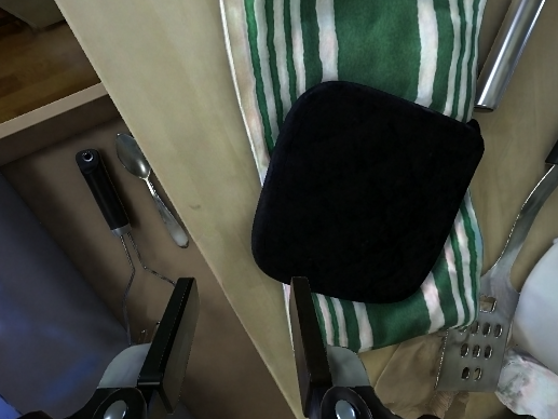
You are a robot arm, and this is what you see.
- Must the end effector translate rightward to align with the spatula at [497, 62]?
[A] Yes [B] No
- [A]
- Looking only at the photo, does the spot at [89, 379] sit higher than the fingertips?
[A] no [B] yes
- [A]
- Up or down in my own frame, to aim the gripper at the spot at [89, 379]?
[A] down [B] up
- [A]
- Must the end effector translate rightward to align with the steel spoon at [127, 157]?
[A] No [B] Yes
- [A]
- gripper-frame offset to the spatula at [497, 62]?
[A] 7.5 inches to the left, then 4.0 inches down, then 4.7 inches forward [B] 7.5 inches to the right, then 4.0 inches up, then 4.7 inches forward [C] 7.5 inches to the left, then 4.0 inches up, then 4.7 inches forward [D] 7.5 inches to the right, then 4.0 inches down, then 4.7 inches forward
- [B]
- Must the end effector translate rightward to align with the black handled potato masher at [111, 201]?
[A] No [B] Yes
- [A]
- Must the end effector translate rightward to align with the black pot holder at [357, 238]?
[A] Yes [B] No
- [A]
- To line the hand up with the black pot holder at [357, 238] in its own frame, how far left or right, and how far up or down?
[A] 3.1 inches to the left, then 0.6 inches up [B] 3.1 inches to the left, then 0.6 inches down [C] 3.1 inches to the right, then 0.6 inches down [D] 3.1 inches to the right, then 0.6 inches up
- [C]
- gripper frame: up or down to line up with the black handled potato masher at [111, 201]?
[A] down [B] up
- [A]
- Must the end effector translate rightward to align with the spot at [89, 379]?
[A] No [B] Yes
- [A]
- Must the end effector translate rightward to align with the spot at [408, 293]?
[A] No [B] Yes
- [B]
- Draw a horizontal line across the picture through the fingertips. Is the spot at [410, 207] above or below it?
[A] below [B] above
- [B]
